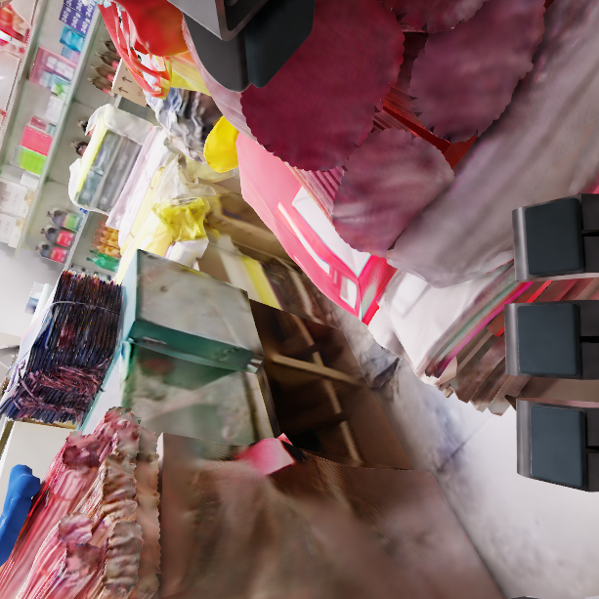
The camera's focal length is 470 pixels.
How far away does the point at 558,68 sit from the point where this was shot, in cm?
23.6
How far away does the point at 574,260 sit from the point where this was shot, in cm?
14.2
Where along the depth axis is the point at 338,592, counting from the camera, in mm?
733
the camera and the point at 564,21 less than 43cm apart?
Yep
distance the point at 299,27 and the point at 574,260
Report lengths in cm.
10.3
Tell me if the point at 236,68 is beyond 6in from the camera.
Nope
